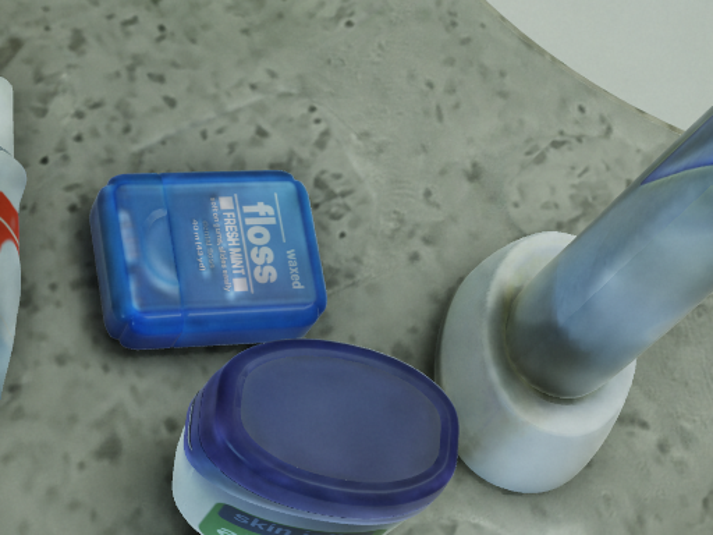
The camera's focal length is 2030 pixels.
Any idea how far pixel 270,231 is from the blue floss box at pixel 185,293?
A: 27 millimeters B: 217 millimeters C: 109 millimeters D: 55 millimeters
A
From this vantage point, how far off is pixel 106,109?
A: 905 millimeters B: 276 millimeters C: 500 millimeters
C
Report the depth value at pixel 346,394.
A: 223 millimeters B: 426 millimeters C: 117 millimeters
B
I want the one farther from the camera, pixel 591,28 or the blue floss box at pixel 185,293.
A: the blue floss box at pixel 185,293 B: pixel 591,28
B
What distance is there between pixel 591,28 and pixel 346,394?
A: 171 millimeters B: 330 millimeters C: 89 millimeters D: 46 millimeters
B
